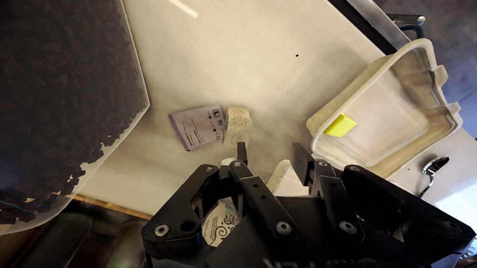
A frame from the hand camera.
how much do i slide the jaws over and up or down so they're lined up on the white foam clamshell container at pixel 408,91
(in cm) Roughly is fine.
19cm right, then 4cm up
Left/right offset of the packet at pixel 187,123 with respect to the end effector (cm)? Roughly is fine.
10cm left
Still short of the white foam clamshell container after the jaws advance 5cm straight ahead? Return a boolean.
True
The silver spoon or the cable — which is the hand nearer to?
The cable
Gripper needs to face pixel 405,40. What's the shift across and up/down (cm)? Roughly is fine.
22cm right, then 11cm up
Relative to the gripper, how far over to the left or right is pixel 194,63 (cm)? Roughly is fine.
8cm left
what's the in-plane offset to pixel 239,105 from the tool tip's line
(in cm) Roughly is fine.
2cm left, then 2cm up
